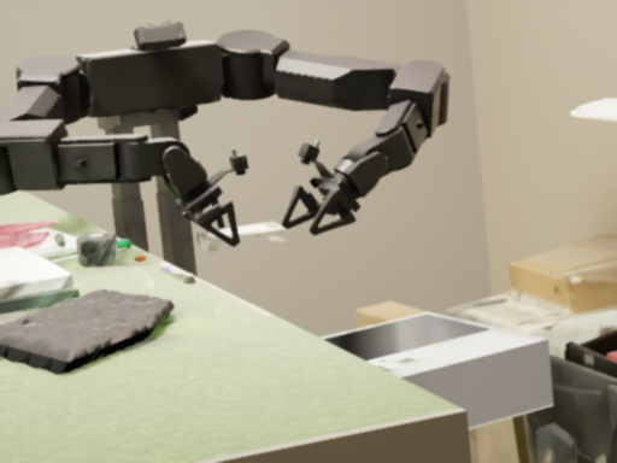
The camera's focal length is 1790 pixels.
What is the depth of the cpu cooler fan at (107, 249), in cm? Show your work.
True span ≈ 8.4 cm
Endpoints: (77, 251), (127, 248)
Span in pixels = sqrt((127 - 77)^2 + (251 - 248)^2) = 50 px
Distance from the camera = focal length * true span / span in pixels = 1790 * 8.4 / 50 = 300.7 cm
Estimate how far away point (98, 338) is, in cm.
232.1
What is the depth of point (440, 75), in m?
3.36
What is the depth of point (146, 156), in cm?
298.8
